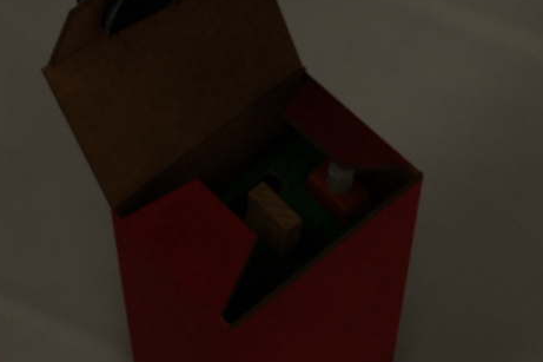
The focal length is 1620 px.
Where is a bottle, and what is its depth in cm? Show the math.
Location: (328, 191)
Edge pixels: (316, 166), (362, 212)
Apparent size = sqrt((362 - 316)^2 + (212 - 166)^2) = 65 px
Actual size: about 2.5 cm
Depth = focal length * actual size / apparent size = 1620 * 2.5 / 65 = 62.3 cm
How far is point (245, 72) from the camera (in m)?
0.614
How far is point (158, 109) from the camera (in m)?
0.596
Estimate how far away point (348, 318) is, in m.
0.655
